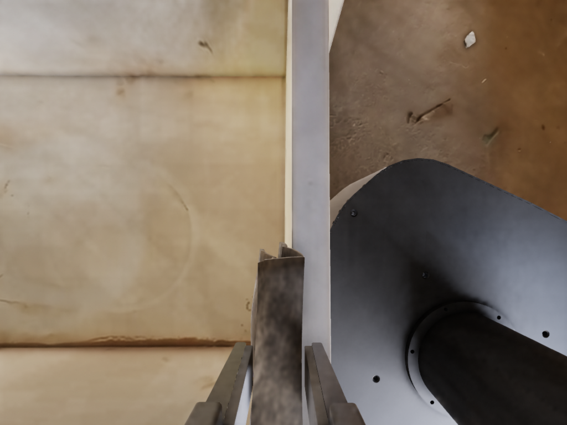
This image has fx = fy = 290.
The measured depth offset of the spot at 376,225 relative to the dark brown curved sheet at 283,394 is thirty-nine centimetres.
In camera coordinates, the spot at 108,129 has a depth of thirty-five centimetres.
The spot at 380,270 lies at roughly fifty centimetres from the camera.
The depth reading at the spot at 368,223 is fifty centimetres.
